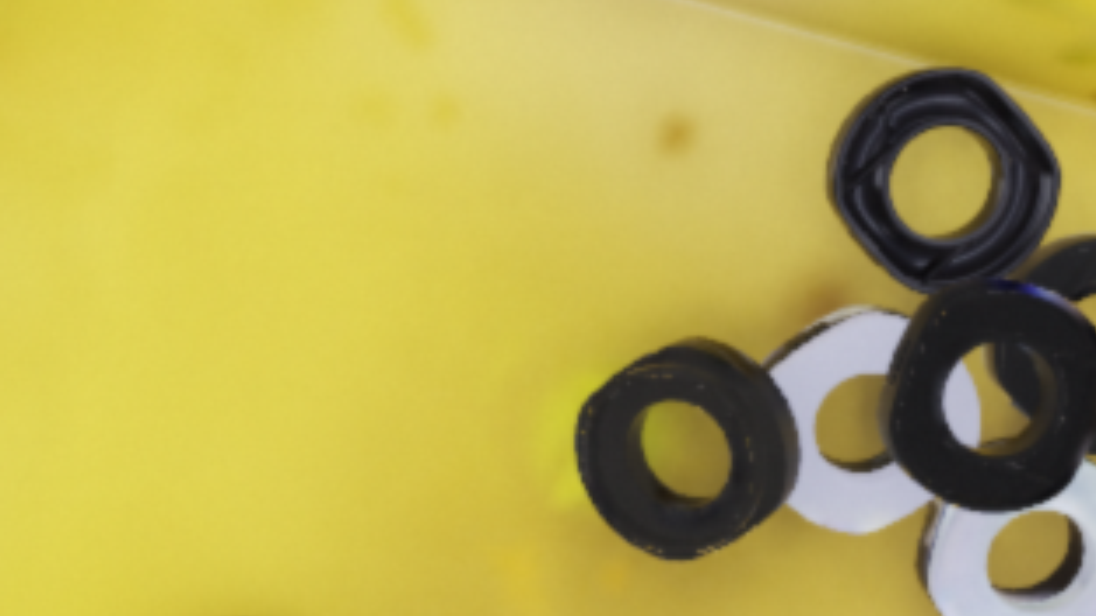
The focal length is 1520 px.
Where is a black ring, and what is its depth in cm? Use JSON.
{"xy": [600, 467], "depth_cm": 18.8}
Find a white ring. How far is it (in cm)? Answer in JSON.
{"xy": [873, 330], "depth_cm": 18.1}
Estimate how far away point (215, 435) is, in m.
0.19
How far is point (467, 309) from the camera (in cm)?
19.1
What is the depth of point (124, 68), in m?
0.18
